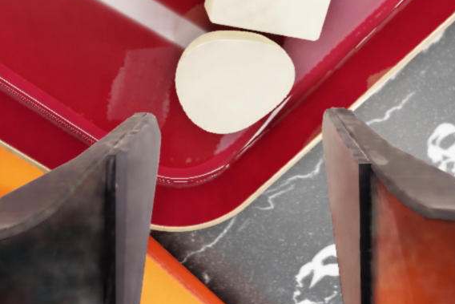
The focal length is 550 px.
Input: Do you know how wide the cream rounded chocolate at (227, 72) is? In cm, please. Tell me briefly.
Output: Around 3.5 cm, I'd say.
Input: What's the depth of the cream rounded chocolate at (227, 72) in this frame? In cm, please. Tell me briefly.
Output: The depth is 16.7 cm.
